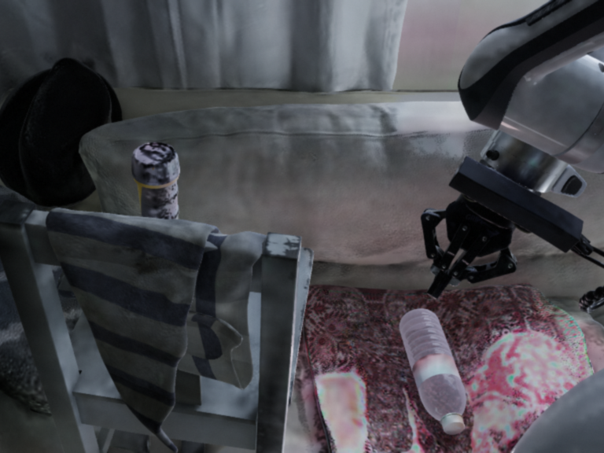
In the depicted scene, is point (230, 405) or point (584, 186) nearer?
point (230, 405)

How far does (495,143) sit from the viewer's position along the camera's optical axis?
2.409 ft

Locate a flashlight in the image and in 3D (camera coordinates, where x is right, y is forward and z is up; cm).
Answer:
(164, 207), at (-15.3, 71.6, 2.1)

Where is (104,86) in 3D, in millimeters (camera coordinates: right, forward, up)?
(-333, 1079, 236)

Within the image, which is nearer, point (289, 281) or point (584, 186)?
point (289, 281)

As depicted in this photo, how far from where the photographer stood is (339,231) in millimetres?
1052

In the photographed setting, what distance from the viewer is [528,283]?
108.6 centimetres

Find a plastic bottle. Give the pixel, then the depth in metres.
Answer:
[440,369], 0.915 metres

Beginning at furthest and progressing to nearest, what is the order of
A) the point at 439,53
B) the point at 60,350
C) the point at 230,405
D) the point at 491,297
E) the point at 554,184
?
the point at 439,53
the point at 491,297
the point at 554,184
the point at 230,405
the point at 60,350

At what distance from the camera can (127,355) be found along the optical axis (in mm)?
575

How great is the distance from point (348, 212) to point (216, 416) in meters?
0.447

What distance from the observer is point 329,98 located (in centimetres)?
122.6

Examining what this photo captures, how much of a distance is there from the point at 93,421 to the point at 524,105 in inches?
21.98

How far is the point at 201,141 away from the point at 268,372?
0.485 meters

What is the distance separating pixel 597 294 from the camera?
0.548m

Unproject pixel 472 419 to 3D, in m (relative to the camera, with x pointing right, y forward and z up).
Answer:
(0.230, 0.893, -0.262)

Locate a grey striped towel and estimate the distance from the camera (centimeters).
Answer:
[129, 270], 52.9 centimeters

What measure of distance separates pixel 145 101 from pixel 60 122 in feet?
0.654

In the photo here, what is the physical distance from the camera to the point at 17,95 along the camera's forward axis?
1.113 m

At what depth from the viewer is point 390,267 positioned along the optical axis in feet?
3.662
